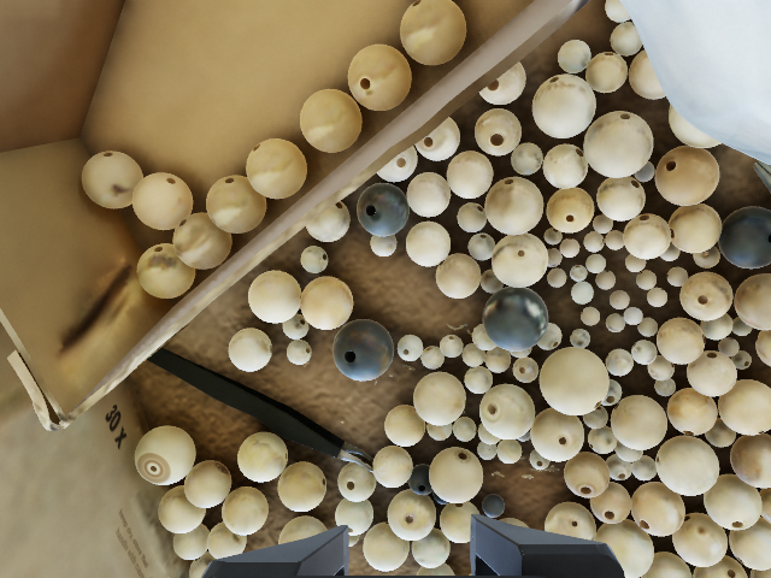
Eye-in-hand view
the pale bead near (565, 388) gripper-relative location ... 0.066 m right, 0.024 m up, 0.084 m forward
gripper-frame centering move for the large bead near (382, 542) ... 0.013 m left, 0.066 m down
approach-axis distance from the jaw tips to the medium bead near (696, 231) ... 0.072 m
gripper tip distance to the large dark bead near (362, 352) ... 0.105 m
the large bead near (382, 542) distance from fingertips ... 0.141 m
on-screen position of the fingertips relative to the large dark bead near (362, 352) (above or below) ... Below
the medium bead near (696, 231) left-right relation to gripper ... Right
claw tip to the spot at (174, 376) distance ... 0.190 m
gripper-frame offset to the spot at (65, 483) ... 0.152 m left, 0.021 m down, 0.091 m forward
